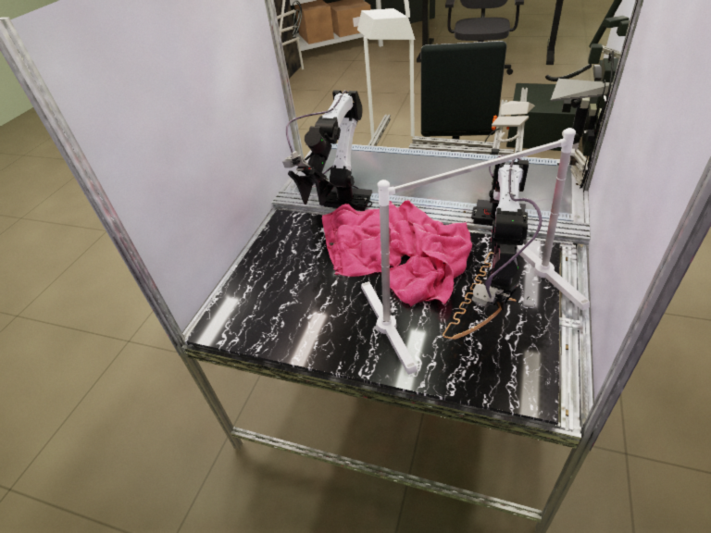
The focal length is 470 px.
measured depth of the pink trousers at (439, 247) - 1.61 m
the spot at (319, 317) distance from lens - 1.50 m
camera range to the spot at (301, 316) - 1.52 m
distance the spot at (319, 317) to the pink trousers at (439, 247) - 0.47 m
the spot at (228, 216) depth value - 1.71 m
